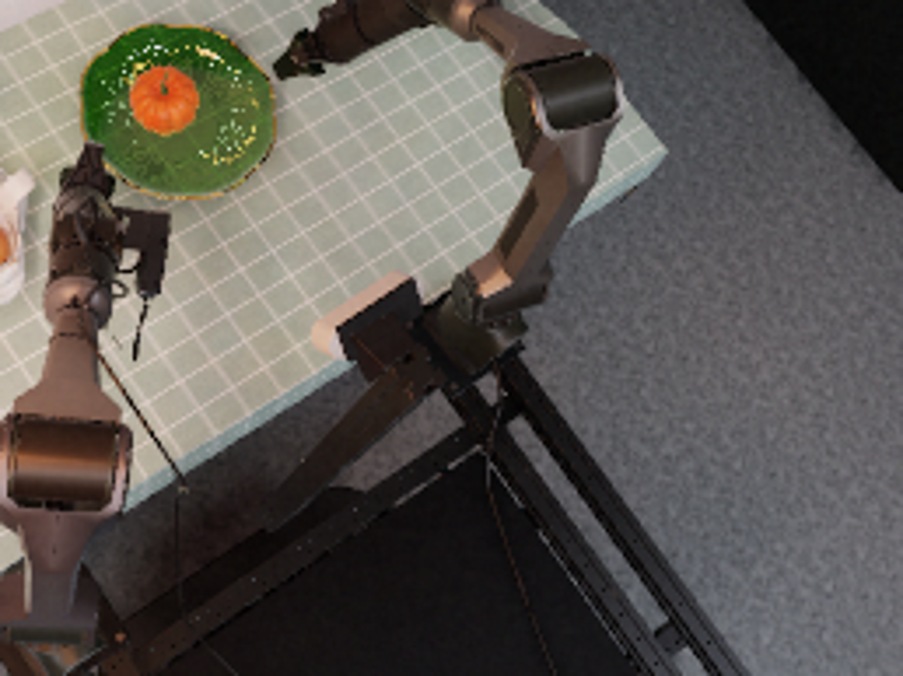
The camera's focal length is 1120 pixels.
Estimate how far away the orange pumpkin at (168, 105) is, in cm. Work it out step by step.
Actual size ~ 8.3 cm
Opposite edges: (140, 77), (188, 125)
Size in pixels = sqrt((188 - 140)**2 + (125 - 77)**2) = 68 px
Depth = focal length * actual size / size in pixels = 1120 * 8.3 / 68 = 136.7 cm
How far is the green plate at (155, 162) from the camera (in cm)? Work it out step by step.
Actual size ~ 24.1 cm
Opposite edges: (80, 112), (273, 112)
Size in pixels = 273 - 80 = 193 px
Depth = focal length * actual size / size in pixels = 1120 * 24.1 / 193 = 139.9 cm
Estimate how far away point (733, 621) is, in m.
2.160
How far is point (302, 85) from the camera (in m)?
1.481
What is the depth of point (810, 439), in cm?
232.3
